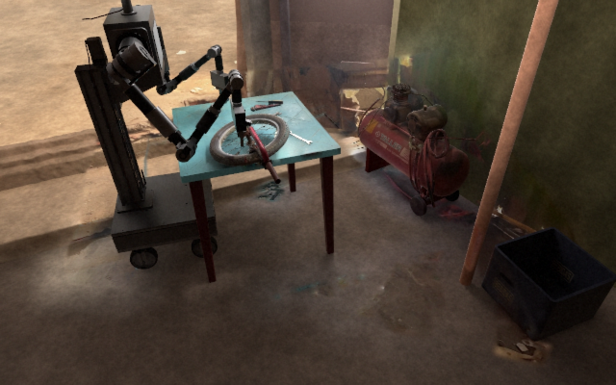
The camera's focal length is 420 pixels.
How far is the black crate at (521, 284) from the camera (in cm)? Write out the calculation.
Physical size ≈ 59.6 cm
Opposite edges: (494, 246), (589, 319)
Size in the image = √((589 − 494)² + (319 − 246)²) = 120 px
Depth = focal length × physical size ÷ size in the image = 420 × 59.6 ÷ 120 = 208.6 cm
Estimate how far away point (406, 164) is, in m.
2.78
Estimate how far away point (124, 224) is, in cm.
225.3
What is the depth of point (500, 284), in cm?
221.1
